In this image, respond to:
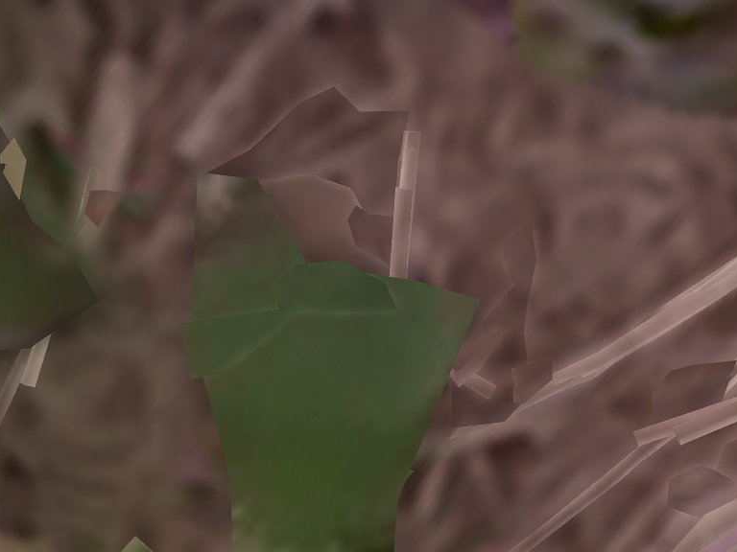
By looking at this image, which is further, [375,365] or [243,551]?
[375,365]

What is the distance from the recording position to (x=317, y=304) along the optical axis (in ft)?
0.531

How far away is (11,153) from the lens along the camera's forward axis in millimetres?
163

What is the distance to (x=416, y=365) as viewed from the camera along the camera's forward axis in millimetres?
162

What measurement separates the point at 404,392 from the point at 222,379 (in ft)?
0.104

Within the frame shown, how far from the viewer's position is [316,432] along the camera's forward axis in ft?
0.492

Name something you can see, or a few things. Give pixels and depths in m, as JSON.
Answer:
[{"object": "green leaf", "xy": [340, 362], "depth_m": 0.158}]

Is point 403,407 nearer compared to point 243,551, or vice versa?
point 243,551

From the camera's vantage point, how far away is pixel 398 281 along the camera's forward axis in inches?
6.69

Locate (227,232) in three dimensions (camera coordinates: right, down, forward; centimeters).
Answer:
(-2.6, -0.8, 16.4)

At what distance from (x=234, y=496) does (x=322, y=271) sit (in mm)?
43

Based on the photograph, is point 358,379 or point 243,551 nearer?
point 243,551

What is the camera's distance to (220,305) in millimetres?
157

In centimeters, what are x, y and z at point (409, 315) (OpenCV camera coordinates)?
(0.8, 0.7, 16.7)

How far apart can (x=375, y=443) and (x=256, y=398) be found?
2.1cm

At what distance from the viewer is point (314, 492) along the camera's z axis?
145 millimetres

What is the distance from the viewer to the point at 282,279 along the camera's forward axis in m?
0.160

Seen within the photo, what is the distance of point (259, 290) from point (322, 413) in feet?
0.082
